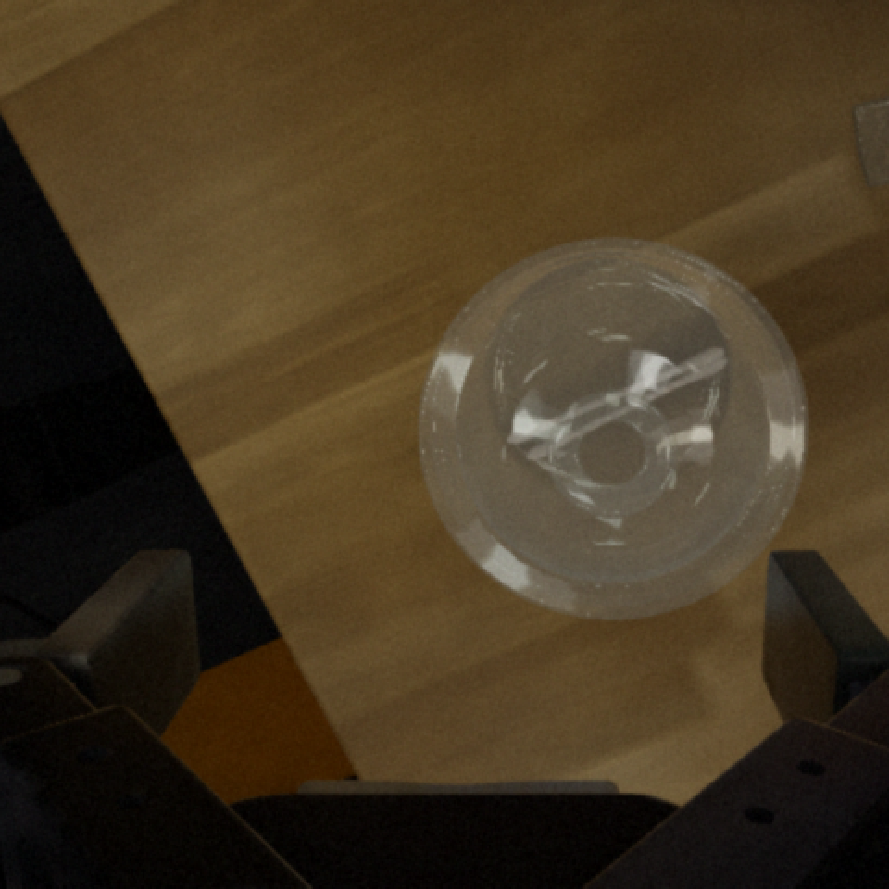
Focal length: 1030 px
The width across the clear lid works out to 9.3 cm.
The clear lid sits 22.6 cm from the camera.
